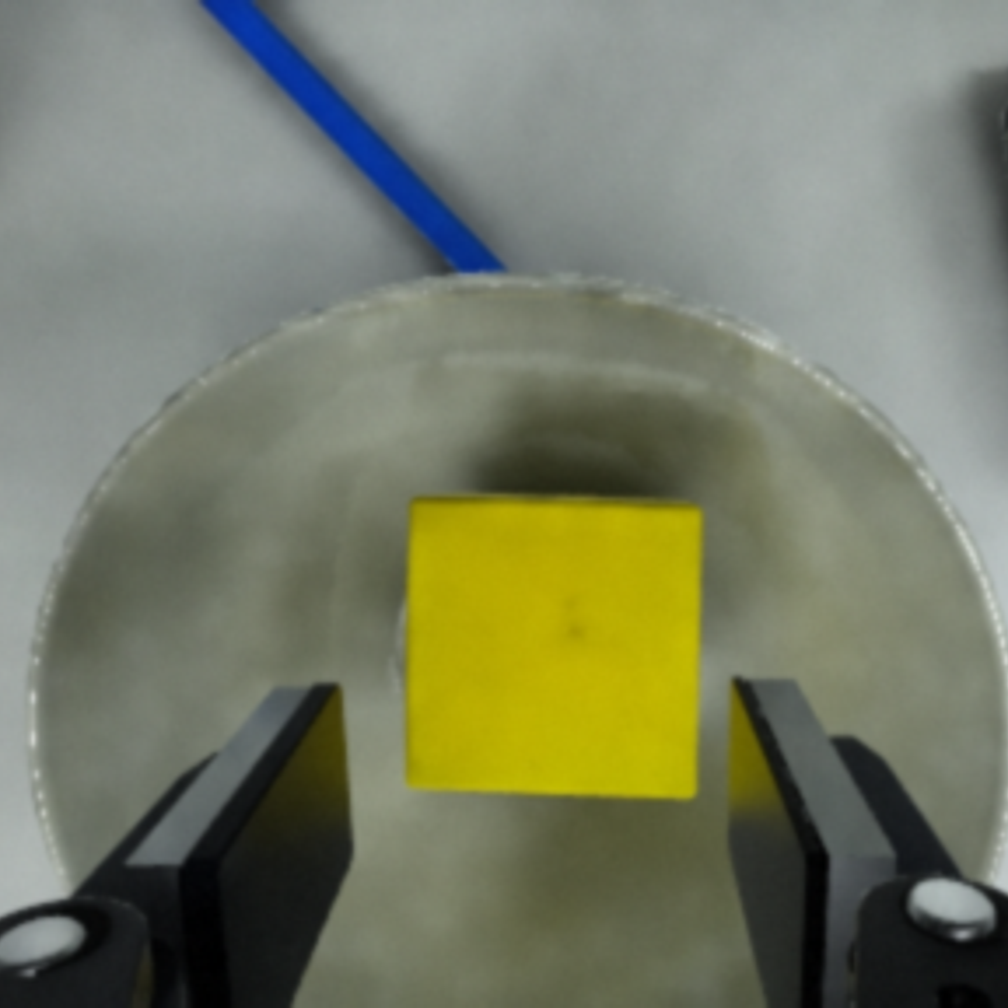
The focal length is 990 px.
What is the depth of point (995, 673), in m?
0.15
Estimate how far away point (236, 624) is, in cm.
19.4
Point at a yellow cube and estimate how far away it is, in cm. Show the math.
Location: (544, 582)
Edges: (549, 794), (556, 497)
Apparent size = sqrt((556 - 549)^2 + (794 - 497)^2) = 297 px
Real size: about 5.0 cm
Depth = focal length * real size / apparent size = 990 * 5.0 / 297 = 16.7 cm
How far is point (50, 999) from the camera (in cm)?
5.6
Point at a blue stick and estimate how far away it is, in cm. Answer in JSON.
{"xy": [246, 29], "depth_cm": 20.3}
